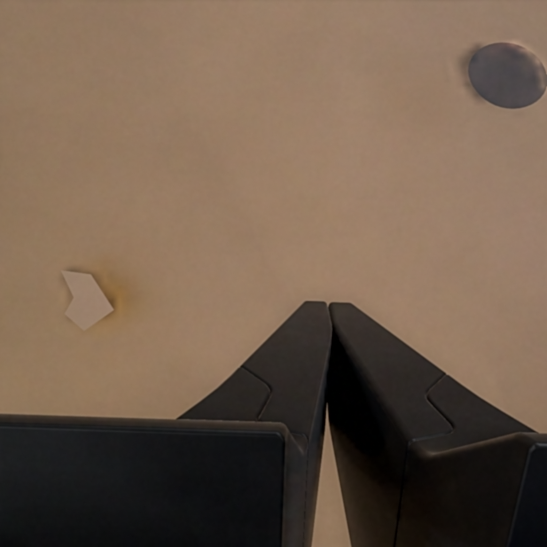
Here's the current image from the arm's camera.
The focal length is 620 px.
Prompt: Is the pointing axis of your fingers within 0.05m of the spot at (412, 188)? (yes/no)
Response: yes

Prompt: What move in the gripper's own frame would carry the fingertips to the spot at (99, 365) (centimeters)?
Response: 5.2cm to the left; 2.5cm down; 2.6cm forward

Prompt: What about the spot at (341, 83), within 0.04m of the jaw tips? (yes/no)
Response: no

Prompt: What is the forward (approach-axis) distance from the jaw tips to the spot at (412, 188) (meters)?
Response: ~0.058m

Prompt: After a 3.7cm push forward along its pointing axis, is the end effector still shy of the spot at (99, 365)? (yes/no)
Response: no

